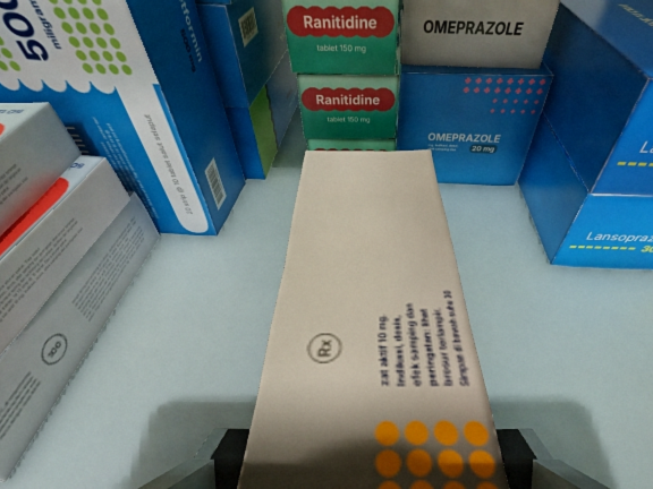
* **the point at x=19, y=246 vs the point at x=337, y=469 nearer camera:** point at x=337, y=469
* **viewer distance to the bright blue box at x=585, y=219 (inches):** 7.8
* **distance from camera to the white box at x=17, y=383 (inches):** 7.0
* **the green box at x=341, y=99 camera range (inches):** 9.8
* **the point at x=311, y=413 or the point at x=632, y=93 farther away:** point at x=632, y=93
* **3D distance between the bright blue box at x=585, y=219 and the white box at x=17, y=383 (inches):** 11.3
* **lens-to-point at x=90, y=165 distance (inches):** 8.5
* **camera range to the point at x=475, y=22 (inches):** 8.8
